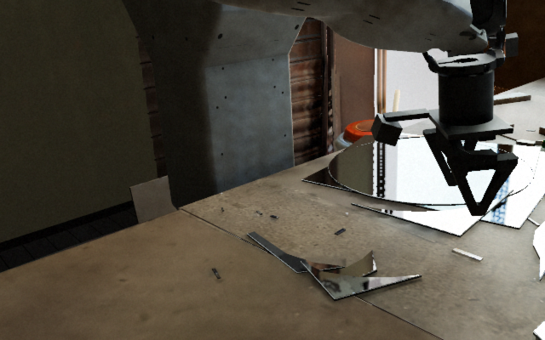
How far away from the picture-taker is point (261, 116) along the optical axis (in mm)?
820

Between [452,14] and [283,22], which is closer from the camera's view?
[452,14]

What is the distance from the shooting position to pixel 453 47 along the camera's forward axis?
0.49 metres

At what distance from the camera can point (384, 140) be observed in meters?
0.55

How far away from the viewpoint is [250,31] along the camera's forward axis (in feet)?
2.38

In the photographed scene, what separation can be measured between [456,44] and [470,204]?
17.5 centimetres

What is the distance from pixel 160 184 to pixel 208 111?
864 mm

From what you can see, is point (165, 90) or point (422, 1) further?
point (165, 90)

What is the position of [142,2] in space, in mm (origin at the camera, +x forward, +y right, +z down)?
(798, -212, -274)

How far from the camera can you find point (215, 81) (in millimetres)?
746

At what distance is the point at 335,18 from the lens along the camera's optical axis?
1.410 ft

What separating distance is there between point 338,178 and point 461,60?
28.0cm

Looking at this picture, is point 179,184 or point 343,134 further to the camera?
point 343,134

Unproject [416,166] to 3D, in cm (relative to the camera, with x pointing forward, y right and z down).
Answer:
(79.6, 23.4, -0.6)

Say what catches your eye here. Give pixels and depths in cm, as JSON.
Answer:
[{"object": "mirror scrap", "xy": [362, 271], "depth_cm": 51.2}, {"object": "flat angled scrap", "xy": [267, 246], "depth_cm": 57.6}]

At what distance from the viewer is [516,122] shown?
1.01 m

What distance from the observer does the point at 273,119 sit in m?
0.84

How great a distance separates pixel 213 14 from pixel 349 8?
0.30m
